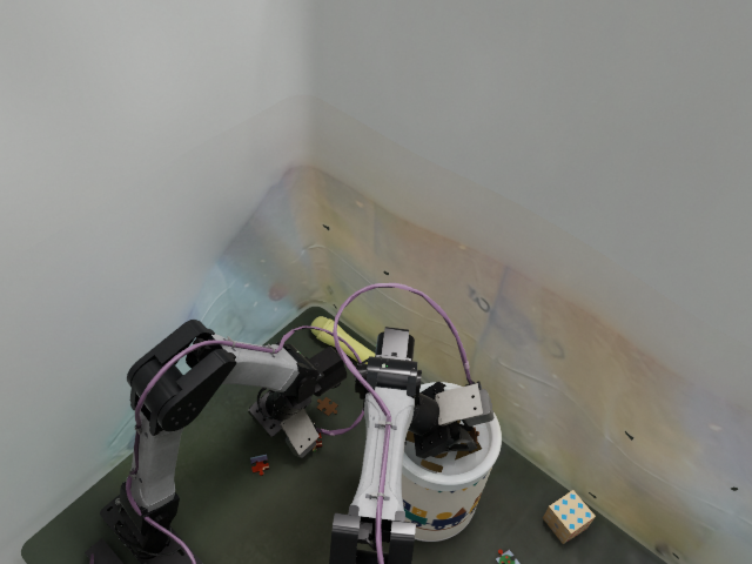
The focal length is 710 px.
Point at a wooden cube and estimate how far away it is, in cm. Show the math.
Location: (570, 521)
Edges: (552, 529), (585, 504)
Size in pixels = sqrt((585 - 552)**2 + (529 - 504)**2) = 41 px
Actual size ~ 7.4 cm
Depth = focal length * actual size / size in pixels = 710 * 7.4 / 41 = 128.1 cm
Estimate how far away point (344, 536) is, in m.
0.773
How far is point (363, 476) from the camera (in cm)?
82.7
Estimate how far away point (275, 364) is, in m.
1.065
